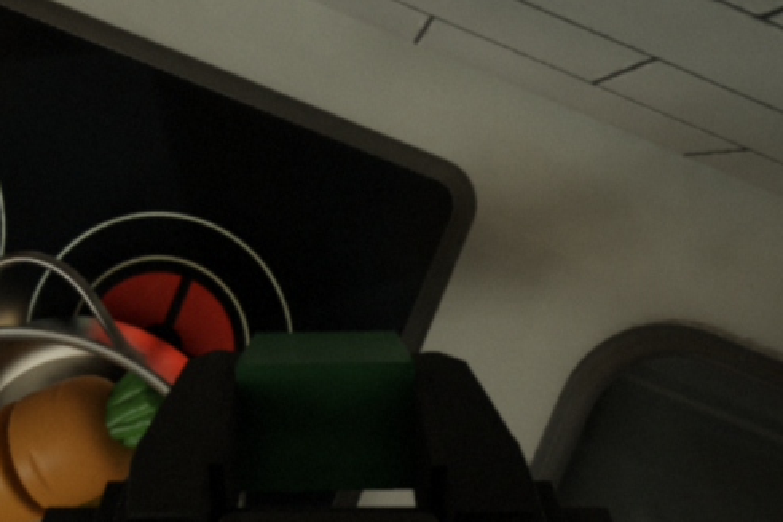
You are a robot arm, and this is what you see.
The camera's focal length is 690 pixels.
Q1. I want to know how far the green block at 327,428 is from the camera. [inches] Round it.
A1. 5 inches

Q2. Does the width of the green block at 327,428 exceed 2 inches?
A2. no

